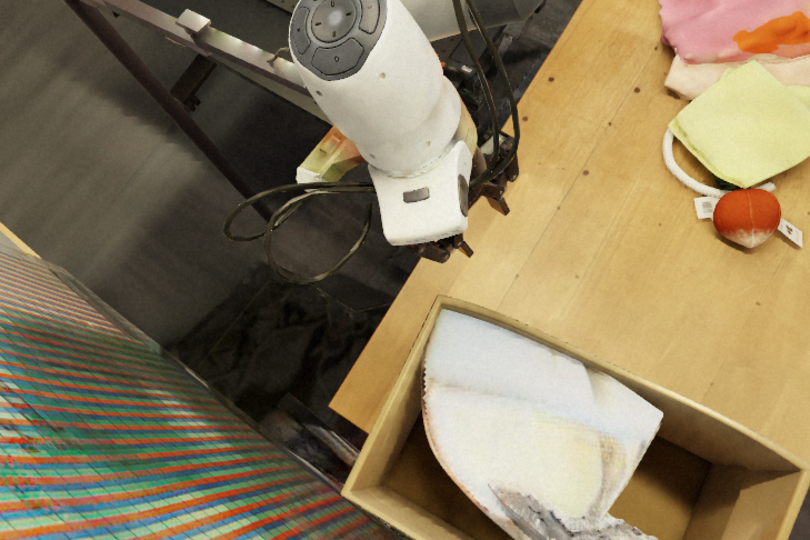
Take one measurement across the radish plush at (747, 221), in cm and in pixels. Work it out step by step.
Physical size ≈ 7.9 cm
Opposite edges: (741, 244), (758, 189)
Apparent size = √((758 - 741)² + (244 - 189)²) = 58 px
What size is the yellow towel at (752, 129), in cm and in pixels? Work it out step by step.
Physical size ≈ 16.9 cm
Opposite edges: (709, 169), (800, 85)
Apparent size = √((800 - 709)² + (169 - 85)²) = 124 px
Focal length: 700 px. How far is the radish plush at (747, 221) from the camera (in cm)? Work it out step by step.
Depth = focal length × physical size / apparent size = 700 × 7.9 / 58 = 95.3 cm
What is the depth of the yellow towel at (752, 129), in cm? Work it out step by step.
Depth = focal length × physical size / apparent size = 700 × 16.9 / 124 = 95.4 cm
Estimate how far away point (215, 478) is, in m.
1.262
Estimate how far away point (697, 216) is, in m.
1.050
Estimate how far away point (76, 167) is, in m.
2.419
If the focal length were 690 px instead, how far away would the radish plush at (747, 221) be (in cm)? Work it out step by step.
Depth = focal length × physical size / apparent size = 690 × 7.9 / 58 = 94.0 cm
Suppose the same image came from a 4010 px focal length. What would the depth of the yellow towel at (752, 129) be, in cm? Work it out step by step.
Depth = focal length × physical size / apparent size = 4010 × 16.9 / 124 = 546.5 cm
